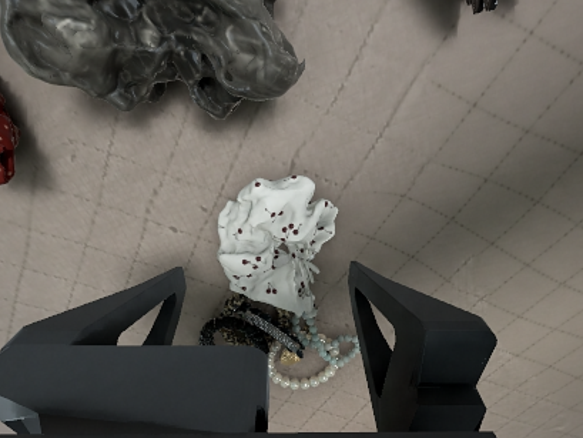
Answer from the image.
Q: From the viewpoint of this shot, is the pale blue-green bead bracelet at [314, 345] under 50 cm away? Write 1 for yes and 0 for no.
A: 1
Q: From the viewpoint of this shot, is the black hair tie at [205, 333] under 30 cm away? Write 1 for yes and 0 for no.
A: 1
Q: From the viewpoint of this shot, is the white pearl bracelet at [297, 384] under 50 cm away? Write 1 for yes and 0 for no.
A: 1
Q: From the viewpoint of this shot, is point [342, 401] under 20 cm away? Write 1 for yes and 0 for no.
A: 0
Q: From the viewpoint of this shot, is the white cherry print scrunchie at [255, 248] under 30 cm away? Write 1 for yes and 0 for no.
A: 1
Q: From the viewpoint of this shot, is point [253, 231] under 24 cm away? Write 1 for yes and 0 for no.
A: 1
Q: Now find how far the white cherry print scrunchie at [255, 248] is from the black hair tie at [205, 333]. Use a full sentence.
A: distance from the black hair tie at [205, 333] to the white cherry print scrunchie at [255, 248] is roughly 8.9 cm
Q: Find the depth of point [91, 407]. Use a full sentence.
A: From the look of it, point [91, 407] is 6.5 cm from the camera.
